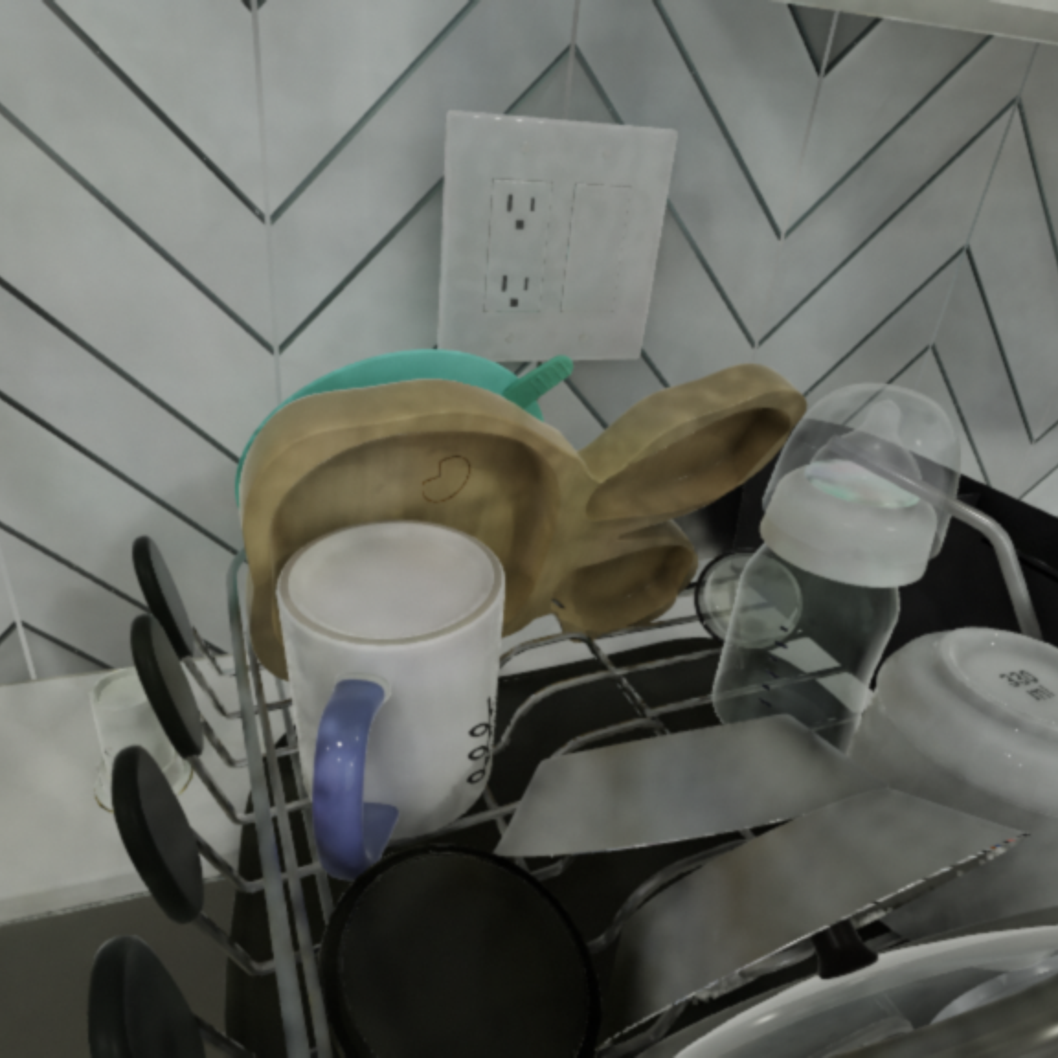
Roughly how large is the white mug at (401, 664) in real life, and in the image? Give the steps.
True span ≈ 12.3 cm
Edges: (381, 519), (426, 833)
Span in the image = √((426 - 381)² + (833 - 519)²) = 317 px
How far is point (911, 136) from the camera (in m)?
0.44
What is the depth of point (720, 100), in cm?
39.2
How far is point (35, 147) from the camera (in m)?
0.31
